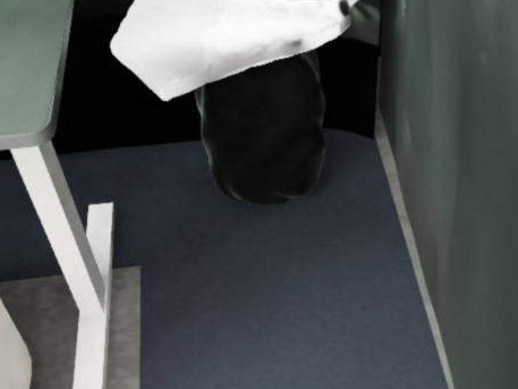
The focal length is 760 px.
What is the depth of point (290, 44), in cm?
153.4
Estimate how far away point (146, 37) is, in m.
1.50
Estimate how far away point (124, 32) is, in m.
1.52
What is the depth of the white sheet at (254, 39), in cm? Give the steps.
True size ≈ 44.7 cm
Edge pixels: (112, 39), (333, 39)
Size in the image = 333 - 112 = 221 px
Depth = focal length × true size / size in the image = 760 × 44.7 / 221 = 153.7 cm
